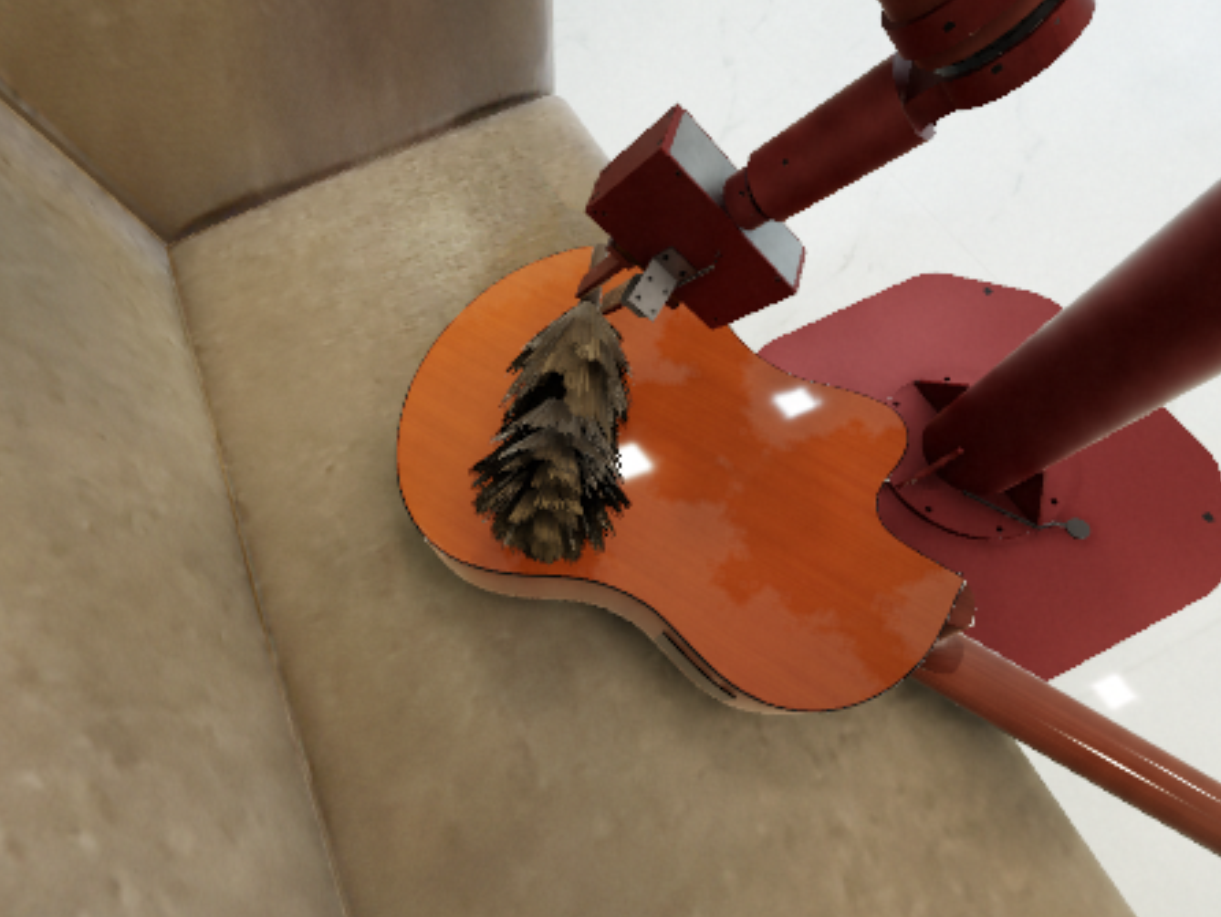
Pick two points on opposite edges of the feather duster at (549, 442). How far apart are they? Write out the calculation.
Actual span ≈ 18.7 cm
Opposite edges: (546, 563), (553, 320)
Apparent span = √((553 − 546)² + (563 − 320)²) = 243 px
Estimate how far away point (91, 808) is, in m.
0.344
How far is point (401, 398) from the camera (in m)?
0.680
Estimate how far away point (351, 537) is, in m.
0.621
